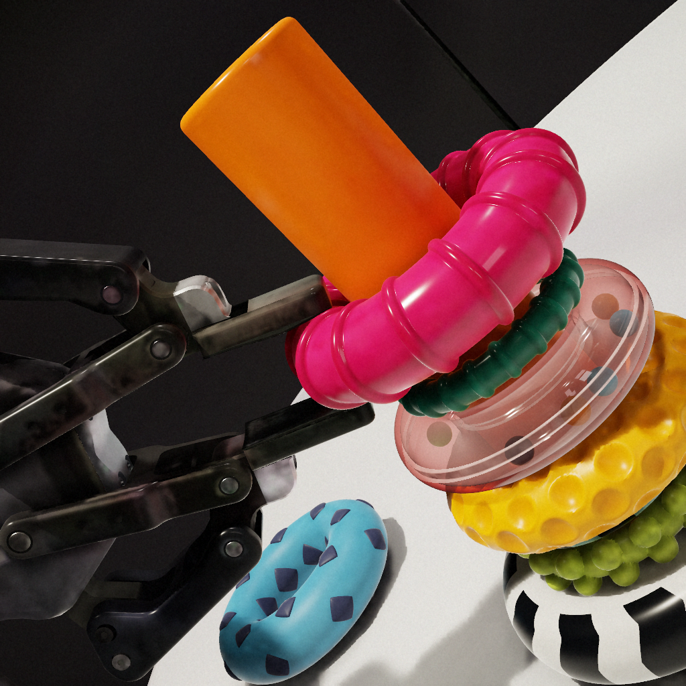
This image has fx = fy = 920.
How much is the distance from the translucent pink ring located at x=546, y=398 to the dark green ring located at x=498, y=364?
Around 0.6 inches, point to point.

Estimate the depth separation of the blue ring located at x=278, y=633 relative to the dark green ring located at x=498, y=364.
Estimated 6.0 inches.

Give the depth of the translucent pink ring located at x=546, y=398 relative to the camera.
The translucent pink ring located at x=546, y=398 sits about 8.8 inches away.

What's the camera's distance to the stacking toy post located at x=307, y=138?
Roughly 8.8 inches.

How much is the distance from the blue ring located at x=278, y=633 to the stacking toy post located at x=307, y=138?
Around 9.2 inches, point to point.

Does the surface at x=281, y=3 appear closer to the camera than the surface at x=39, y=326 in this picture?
No

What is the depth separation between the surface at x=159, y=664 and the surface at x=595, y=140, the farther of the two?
The surface at x=595, y=140 sits 5.6 inches further back.

